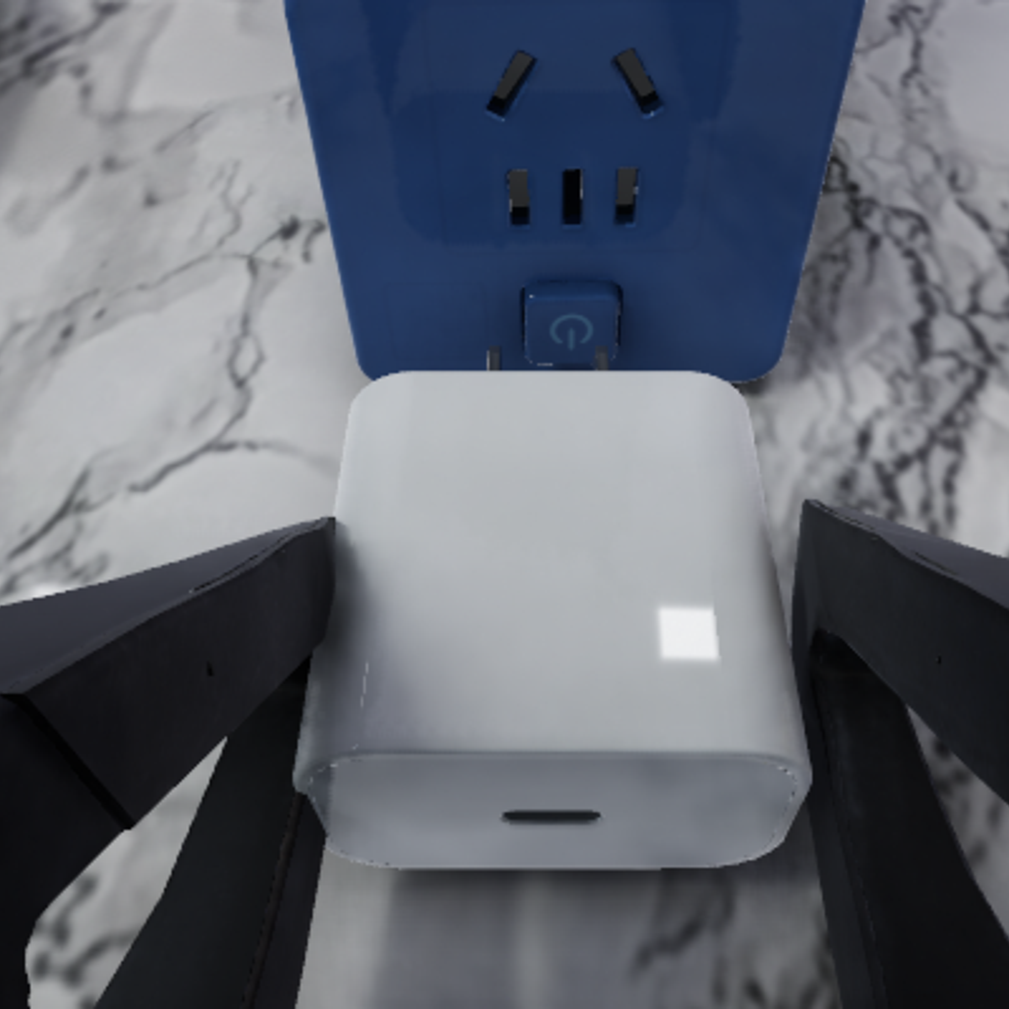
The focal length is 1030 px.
<question>Ignore everything else; how wide is the white plug adapter at pixel (498, 694)? Use a full sentence.</question>
<answer>A gripper closing on the white plug adapter at pixel (498, 694) needs an opening of about 1.5 in.</answer>
<question>camera to the white plug adapter at pixel (498, 694) distance pls
Use a full sentence.</question>
<answer>The camera is separated from the white plug adapter at pixel (498, 694) by 3.2 in.</answer>
